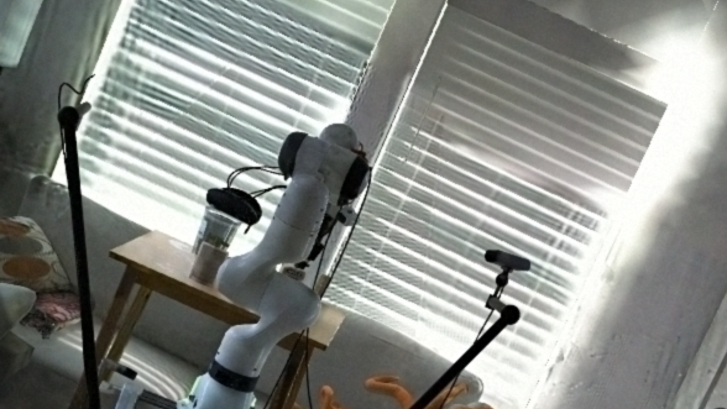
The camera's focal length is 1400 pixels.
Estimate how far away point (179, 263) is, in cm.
379.0
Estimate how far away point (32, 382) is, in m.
4.040
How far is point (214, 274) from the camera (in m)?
3.666
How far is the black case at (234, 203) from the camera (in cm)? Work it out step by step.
Physical size ≈ 15.3 cm
Edges: (215, 187), (256, 222)
Size in pixels = √((256 − 215)² + (222 − 187)²) = 54 px
Distance from the camera = focal length × physical size / size in pixels = 1400 × 15.3 / 54 = 396.7 cm
